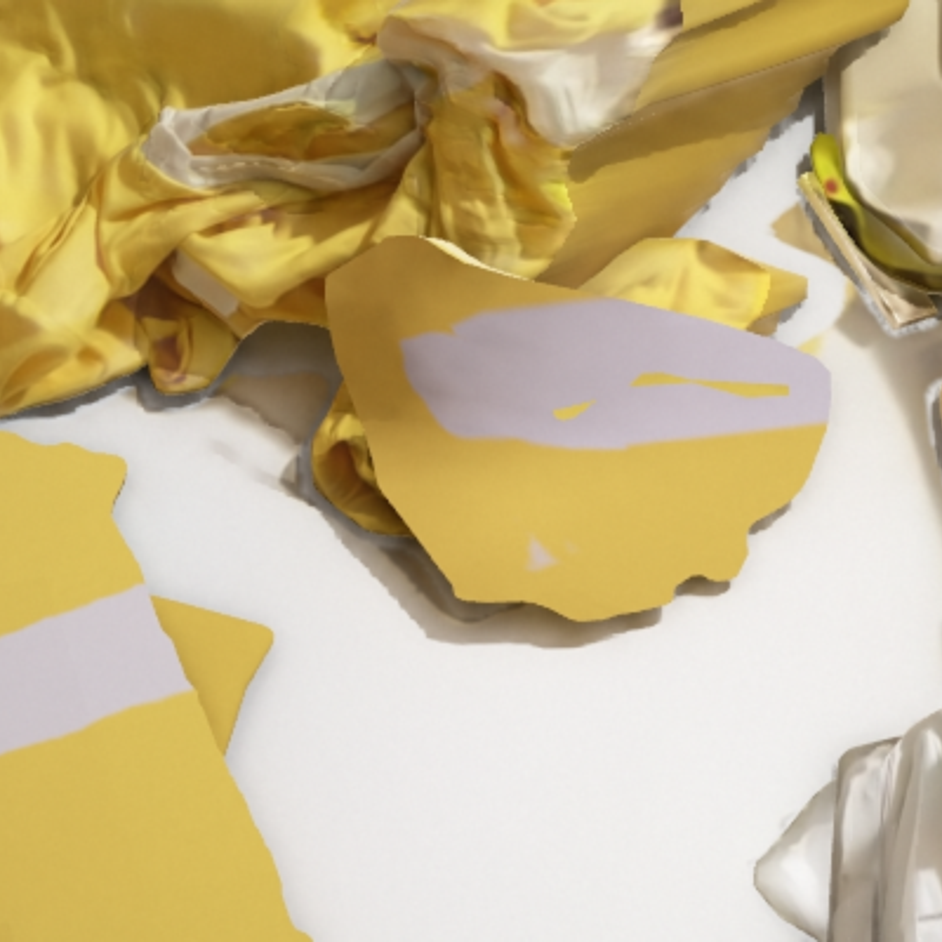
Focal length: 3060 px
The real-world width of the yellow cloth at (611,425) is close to 0.14 m.
